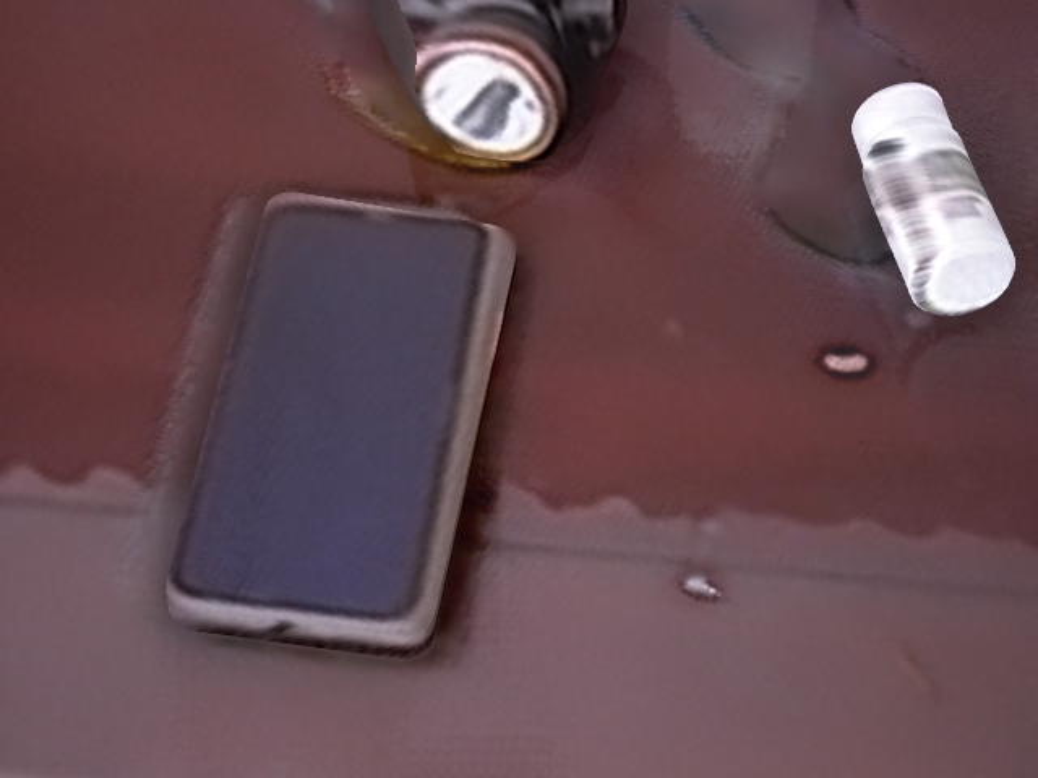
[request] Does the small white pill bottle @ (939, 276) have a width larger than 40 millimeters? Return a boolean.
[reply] false
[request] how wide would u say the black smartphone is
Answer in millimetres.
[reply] 73 millimeters
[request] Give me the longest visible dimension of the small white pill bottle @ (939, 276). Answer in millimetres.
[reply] 58 millimeters
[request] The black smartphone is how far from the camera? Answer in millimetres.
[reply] 703 millimeters
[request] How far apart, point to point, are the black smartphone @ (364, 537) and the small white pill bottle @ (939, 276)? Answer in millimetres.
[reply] 175 millimeters
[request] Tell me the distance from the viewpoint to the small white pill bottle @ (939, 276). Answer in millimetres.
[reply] 741 millimeters
